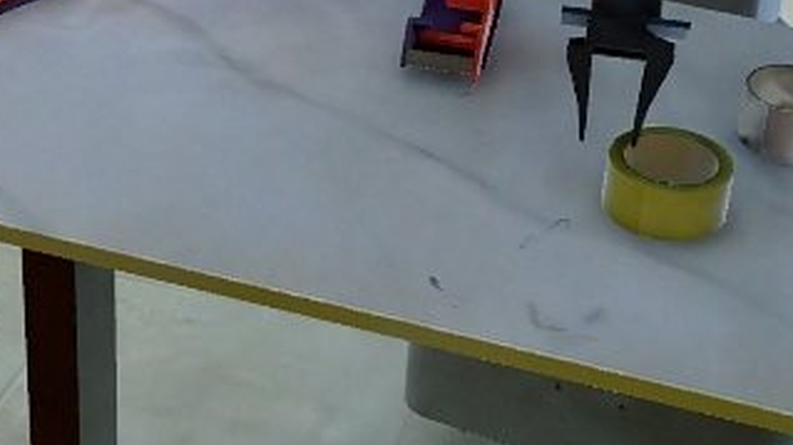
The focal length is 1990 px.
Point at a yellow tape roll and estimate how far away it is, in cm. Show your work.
Position in the image: (689, 200)
Edges: (604, 173), (730, 194)
Size in pixels = √((730 - 604)² + (194 - 173)²) = 128 px
Real size ≈ 10.3 cm
Distance from the camera = focal length · real size / size in pixels = 1990 · 10.3 / 128 = 160.1 cm
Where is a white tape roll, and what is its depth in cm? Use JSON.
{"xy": [771, 125], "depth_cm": 169.6}
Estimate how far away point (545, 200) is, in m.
1.632
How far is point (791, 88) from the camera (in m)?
1.762
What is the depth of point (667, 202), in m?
1.573
